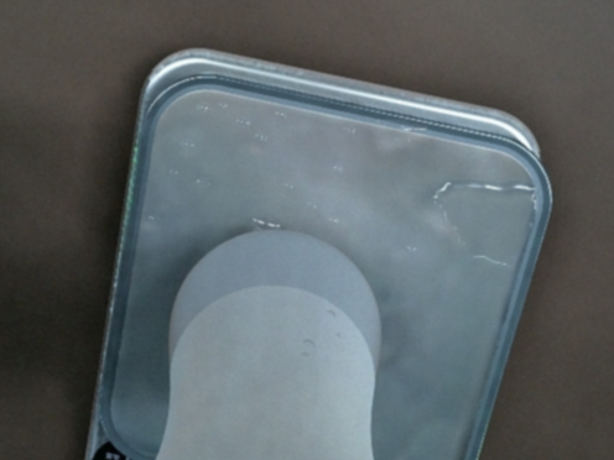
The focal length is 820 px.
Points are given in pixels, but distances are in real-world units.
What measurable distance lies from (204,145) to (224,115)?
0.01 metres

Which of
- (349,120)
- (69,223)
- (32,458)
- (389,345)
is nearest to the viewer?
(349,120)

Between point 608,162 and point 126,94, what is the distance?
0.599 ft

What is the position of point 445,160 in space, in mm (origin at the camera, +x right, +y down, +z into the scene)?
(46, -23, 273)

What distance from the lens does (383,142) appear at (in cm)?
27.2

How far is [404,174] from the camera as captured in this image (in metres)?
0.28

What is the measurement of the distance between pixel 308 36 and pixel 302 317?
12.6cm

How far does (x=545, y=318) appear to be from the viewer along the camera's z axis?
0.33m

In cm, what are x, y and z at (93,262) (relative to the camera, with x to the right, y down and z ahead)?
(-8.5, 1.3, 32.7)

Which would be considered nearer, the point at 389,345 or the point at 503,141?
the point at 503,141

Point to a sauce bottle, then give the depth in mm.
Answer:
(302,364), 192 mm

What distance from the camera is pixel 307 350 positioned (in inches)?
7.88

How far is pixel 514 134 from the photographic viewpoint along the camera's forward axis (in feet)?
0.94

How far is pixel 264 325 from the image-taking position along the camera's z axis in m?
0.21

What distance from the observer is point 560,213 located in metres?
0.31

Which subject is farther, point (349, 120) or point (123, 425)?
point (123, 425)

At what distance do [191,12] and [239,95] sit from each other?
5.0 cm

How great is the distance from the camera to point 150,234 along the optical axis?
285 mm
